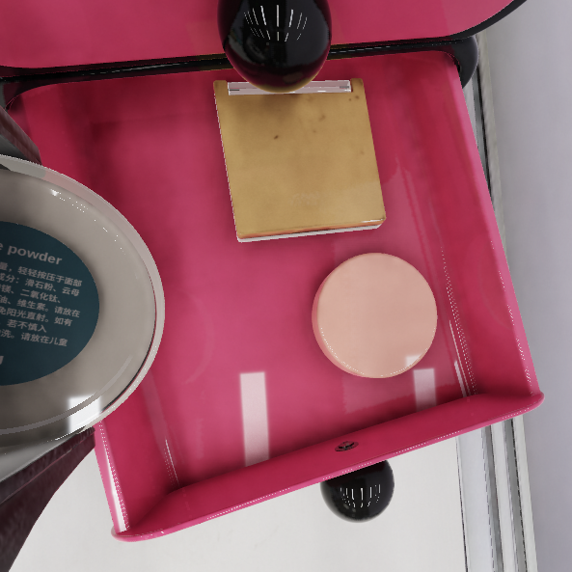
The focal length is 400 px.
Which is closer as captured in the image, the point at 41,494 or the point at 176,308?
the point at 41,494

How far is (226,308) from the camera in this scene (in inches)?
7.27

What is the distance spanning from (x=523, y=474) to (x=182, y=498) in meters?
0.29

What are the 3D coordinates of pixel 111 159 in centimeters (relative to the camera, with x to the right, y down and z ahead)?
(-7.2, -5.1, 19.3)

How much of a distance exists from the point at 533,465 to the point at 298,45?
35.1 cm

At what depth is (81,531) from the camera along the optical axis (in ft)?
0.76

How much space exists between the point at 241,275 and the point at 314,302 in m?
0.04

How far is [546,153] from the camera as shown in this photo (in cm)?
29.4

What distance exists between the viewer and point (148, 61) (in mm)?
146

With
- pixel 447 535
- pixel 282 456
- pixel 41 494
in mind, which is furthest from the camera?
pixel 447 535

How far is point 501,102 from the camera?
0.35m

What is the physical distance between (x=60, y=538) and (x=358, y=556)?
17.4 cm

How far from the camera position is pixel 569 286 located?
0.27 m

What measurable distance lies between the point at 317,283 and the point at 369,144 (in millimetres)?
68

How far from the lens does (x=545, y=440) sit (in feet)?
0.94

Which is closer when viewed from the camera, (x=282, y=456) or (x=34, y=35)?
(x=34, y=35)

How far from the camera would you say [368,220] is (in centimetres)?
18.5

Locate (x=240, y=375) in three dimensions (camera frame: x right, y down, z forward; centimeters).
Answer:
(-1.8, 4.2, 18.0)

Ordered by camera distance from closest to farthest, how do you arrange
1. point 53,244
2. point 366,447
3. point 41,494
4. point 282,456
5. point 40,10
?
point 41,494 < point 53,244 < point 40,10 < point 366,447 < point 282,456

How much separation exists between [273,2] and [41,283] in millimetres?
84

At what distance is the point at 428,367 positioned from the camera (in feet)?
0.61

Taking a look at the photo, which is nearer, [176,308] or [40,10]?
[40,10]

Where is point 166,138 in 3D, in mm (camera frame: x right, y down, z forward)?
(-50, -63, 196)
